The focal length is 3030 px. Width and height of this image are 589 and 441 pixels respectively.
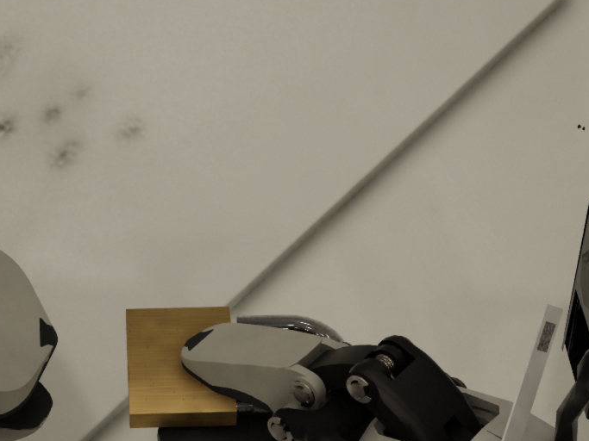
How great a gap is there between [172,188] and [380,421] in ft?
0.831

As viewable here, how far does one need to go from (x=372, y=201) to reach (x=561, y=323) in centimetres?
8.2

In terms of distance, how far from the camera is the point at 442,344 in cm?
108.0

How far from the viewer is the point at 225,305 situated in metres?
1.074

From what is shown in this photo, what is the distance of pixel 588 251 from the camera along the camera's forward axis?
3.010ft

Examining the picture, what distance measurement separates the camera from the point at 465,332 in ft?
3.549

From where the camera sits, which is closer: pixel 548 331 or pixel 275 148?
pixel 548 331

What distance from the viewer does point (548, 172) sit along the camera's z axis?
1109mm

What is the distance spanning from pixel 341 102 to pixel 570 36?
0.305ft

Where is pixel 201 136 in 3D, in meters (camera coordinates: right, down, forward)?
(-0.034, -0.031, 1.101)

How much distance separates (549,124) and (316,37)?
3.62 inches

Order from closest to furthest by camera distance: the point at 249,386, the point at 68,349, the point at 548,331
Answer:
the point at 548,331, the point at 249,386, the point at 68,349

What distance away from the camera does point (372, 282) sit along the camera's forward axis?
108.9 centimetres

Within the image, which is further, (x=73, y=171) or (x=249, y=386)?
(x=73, y=171)

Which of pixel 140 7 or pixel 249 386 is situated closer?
pixel 249 386

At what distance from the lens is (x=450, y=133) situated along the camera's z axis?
111.4 cm

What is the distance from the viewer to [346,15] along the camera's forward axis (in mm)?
1123

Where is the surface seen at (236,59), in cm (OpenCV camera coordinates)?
(-2.1, -6.0, 111.4)

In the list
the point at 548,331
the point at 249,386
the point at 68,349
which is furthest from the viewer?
the point at 68,349

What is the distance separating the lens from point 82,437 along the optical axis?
41.40 inches

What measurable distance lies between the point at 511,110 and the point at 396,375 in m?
0.272

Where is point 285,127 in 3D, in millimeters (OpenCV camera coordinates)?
(-3, -34, 1104)

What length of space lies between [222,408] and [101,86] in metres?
0.239
